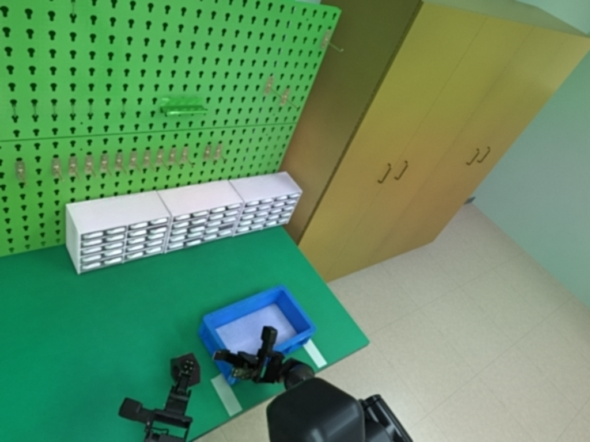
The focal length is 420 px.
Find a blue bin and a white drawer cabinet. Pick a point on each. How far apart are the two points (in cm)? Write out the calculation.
Blue bin: at (284, 303), depth ≈ 173.2 cm
White drawer cabinet: at (125, 216), depth ≈ 155.2 cm
Difference in the image plane ≈ 67.4 cm
Depth difference = 173.2 - 155.2 = 18.0 cm
Total distance = √(difference in the image plane² + depth difference²) = √(67.4² + 18.0²) = 69.8 cm
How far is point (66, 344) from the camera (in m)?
1.378
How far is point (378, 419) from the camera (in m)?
0.960
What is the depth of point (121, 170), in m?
1.544
